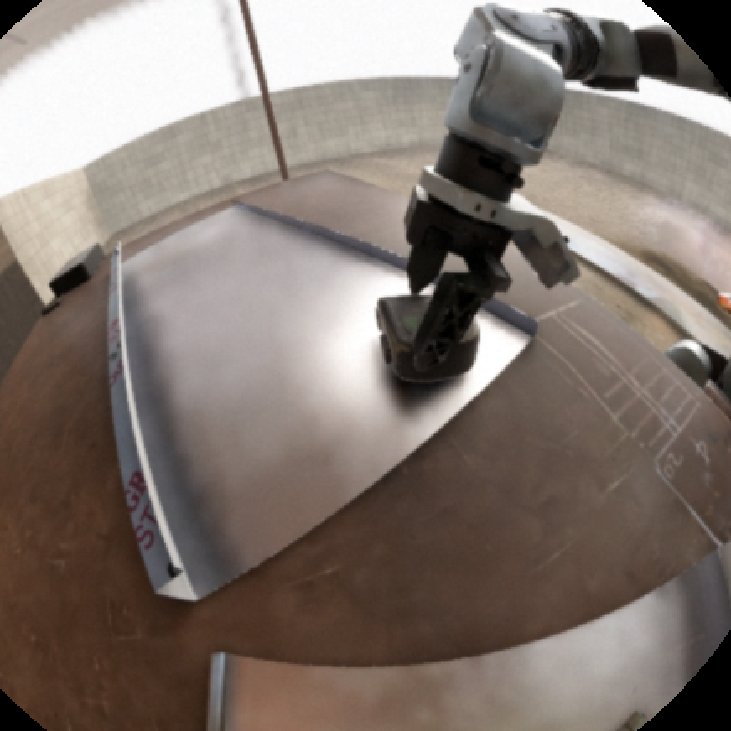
> Range to the silver metal panel seen at (215, 361) in cm? Format: JSON
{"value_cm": 29.8}
> Between the silver metal panel seen at (215, 361) and the spot at pixel (305, 252), how far is it in cm? Format: JSON
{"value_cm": 22.6}
> Is the spot at pixel (305, 252) farther from the camera than the spot at pixel (285, 316), or is it the other way around? Format: JSON
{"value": "spot at pixel (305, 252)"}
> Next: the spot at pixel (376, 275) or the spot at pixel (497, 364), which is closer to the camera? Format: JSON
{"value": "spot at pixel (497, 364)"}
> Length of the straight line joining the spot at pixel (111, 567) and the spot at pixel (322, 508) in cm? Format: JSON
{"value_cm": 17.5}
> Is the spot at pixel (111, 567) more distant from the camera than 6.6 centimetres? Format: JSON
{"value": true}
> What's the depth to the spot at pixel (322, 508) in cm? Format: JSON
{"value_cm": 18.8}
